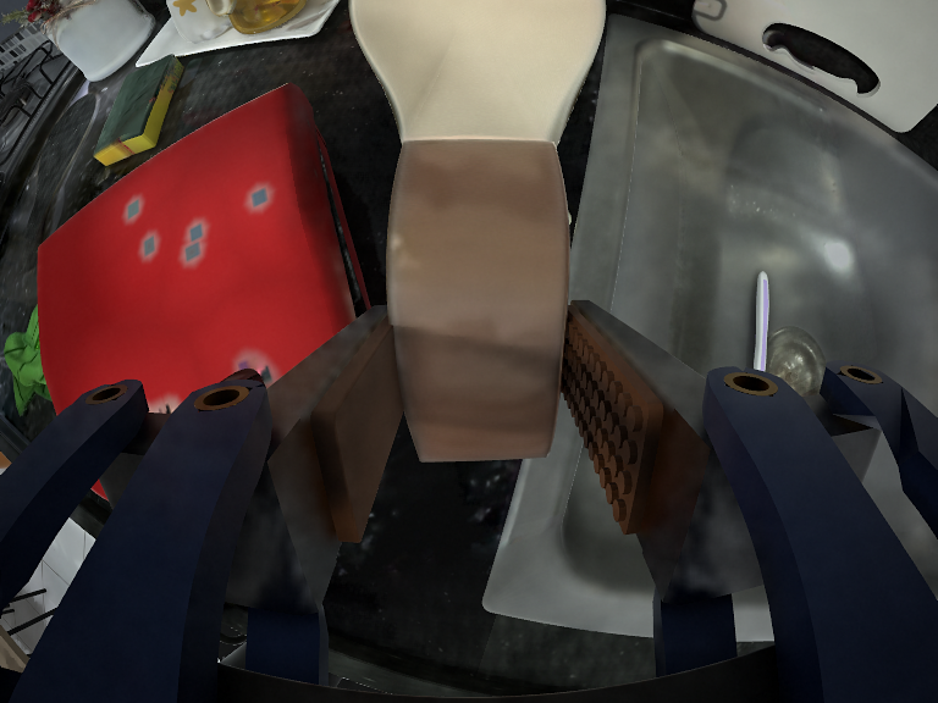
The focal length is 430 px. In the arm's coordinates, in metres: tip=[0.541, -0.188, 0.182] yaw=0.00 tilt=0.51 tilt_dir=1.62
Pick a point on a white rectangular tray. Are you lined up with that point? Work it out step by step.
White rectangular tray: pixel (318, 12)
Going straight down, the gripper lands at: (489, 395)
Error right in the picture ≈ -0.146 m
Error up in the picture ≈ 0.355 m
Picture right, in the arm's axes = (cos(yaw), sin(yaw)) = (cos(0.00), sin(0.00)) = (1.000, 0.000)
Picture up, in the arm's axes = (-sin(yaw), cos(yaw)) = (0.000, 1.000)
Move = error right × picture right + error up × picture up = -0.146 × (1.000, 0.000) + 0.355 × (0.000, 1.000) = (-0.146, 0.355) m
New position = tip + move = (0.541, -0.188) + (-0.146, 0.355) = (0.395, 0.167) m
Distance to move = √((-0.146)² + 0.355²) = 0.384 m
Lined up (within 0.02 m)? 0.384 ≥ 0.02, so no
